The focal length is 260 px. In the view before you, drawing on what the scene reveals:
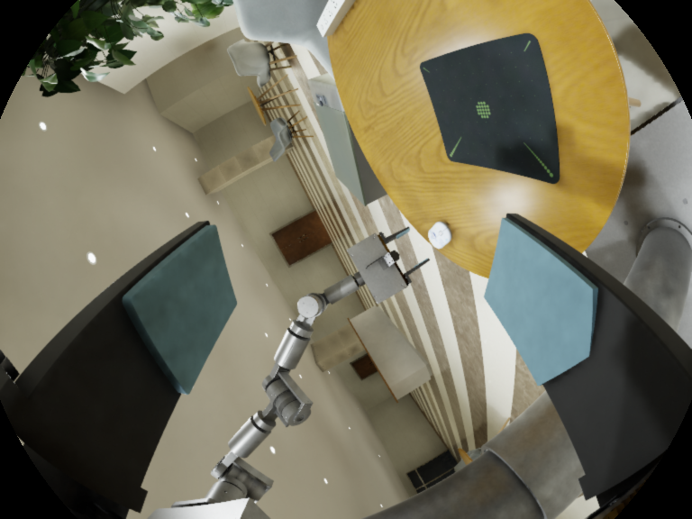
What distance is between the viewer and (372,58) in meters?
0.467

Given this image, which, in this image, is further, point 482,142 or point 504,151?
point 482,142

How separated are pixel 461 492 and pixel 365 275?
0.490 meters

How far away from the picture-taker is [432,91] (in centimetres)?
38.1

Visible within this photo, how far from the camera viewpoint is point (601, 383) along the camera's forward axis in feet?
0.087

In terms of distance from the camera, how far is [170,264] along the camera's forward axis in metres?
0.047

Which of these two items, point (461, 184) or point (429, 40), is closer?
point (429, 40)

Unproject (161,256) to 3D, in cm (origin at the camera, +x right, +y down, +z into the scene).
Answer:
(-4.1, -0.1, 4.7)

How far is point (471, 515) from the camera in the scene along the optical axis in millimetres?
143

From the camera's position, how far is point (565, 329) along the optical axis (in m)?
0.038

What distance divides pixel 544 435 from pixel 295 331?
52.8cm

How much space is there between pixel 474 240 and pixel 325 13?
666mm

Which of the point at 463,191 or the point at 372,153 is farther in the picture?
the point at 372,153

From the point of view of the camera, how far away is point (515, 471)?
0.515 feet

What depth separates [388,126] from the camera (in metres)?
0.604

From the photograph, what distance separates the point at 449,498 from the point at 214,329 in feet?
0.992

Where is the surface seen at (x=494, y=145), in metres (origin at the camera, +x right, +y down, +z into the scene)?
(0.234, -0.180, 0.332)
